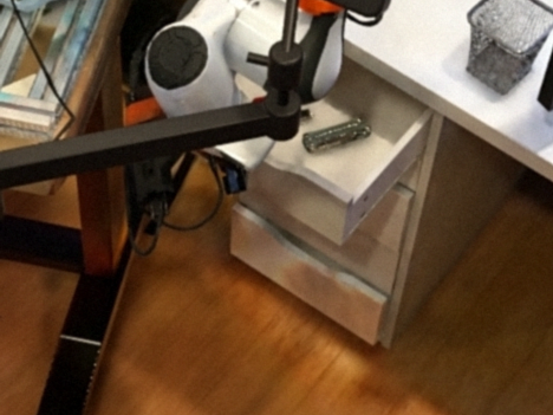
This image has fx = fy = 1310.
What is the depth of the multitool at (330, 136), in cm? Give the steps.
Real size: about 10.0 cm
Opposite edges: (302, 144), (369, 126)
Apparent size = sqrt((369 - 302)^2 + (144 - 126)^2) = 69 px
Distance = focal length * real size / apparent size = 1310 * 10.0 / 69 = 189.9 cm
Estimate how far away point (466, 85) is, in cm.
178.2
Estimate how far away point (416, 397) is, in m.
2.32
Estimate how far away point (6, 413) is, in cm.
221.9
